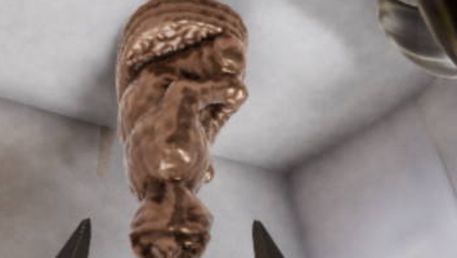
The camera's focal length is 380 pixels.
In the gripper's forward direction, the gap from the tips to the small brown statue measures 0.015 m.
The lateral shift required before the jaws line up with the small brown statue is 0.004 m right.
